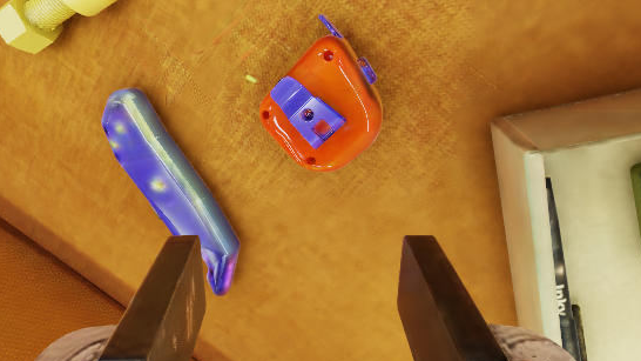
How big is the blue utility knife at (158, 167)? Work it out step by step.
Actual size ≈ 13.2 cm
Edges: (109, 95), (233, 278)
Apparent size = sqrt((233 - 109)^2 + (278 - 95)^2) = 221 px
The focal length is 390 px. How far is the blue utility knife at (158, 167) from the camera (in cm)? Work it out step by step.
Depth = focal length * actual size / apparent size = 390 * 13.2 / 221 = 23.3 cm
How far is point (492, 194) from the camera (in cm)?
21.1
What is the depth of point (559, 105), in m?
0.188
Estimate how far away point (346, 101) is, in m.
0.174
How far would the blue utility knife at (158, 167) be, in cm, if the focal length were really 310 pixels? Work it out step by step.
Depth = focal length * actual size / apparent size = 310 * 13.2 / 221 = 18.5 cm
